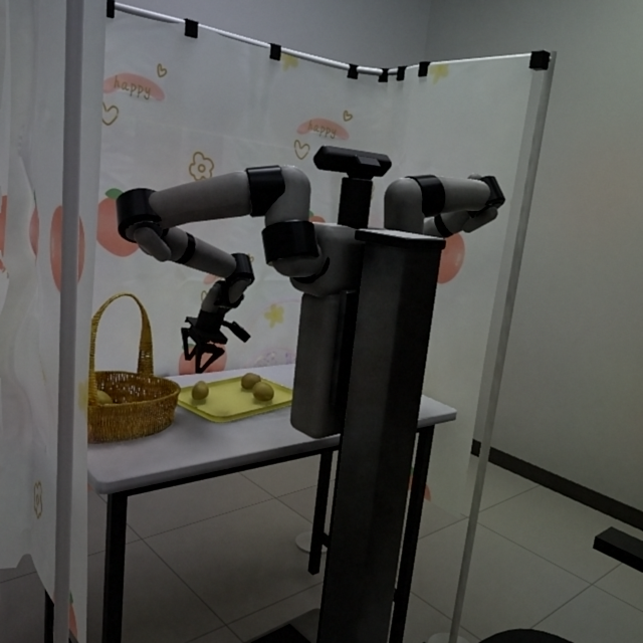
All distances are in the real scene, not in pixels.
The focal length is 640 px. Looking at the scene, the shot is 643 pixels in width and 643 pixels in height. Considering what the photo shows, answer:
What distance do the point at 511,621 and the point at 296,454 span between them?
1.10 m

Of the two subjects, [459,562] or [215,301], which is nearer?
[215,301]

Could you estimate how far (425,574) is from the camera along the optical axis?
2.25m

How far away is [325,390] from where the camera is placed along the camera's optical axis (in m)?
1.22

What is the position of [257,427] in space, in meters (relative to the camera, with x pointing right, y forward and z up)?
(-0.145, 1.463, -0.242)

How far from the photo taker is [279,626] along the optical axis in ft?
5.36

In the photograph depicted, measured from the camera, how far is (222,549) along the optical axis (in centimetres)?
227.6

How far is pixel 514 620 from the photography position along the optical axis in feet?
6.75

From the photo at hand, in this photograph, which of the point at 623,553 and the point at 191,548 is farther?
the point at 191,548

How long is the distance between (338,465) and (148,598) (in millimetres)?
1083

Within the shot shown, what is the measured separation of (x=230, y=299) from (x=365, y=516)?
1.722 ft

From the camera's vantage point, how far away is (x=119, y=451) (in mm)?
1265

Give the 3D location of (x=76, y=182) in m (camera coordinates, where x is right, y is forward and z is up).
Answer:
(-0.353, 0.926, 0.201)

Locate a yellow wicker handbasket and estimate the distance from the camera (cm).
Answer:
[124,423], 129.9 cm

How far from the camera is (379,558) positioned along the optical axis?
1221 millimetres

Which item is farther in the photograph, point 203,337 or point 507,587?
point 507,587

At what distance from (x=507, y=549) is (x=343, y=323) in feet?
5.58

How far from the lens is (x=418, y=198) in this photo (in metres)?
1.26
